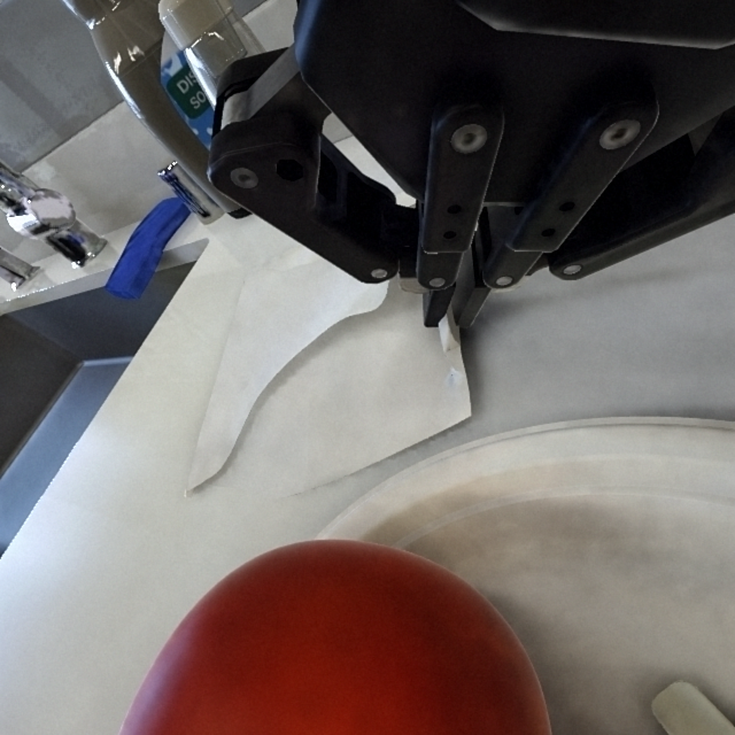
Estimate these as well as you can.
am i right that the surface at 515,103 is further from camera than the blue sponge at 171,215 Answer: Nope
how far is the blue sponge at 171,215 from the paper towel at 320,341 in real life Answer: 321 mm
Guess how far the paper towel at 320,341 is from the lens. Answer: 203 mm
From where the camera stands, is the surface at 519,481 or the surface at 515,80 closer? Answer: The surface at 515,80
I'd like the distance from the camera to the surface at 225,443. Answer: 195 mm
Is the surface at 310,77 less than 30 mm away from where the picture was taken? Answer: Nope
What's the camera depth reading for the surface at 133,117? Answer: 393 mm
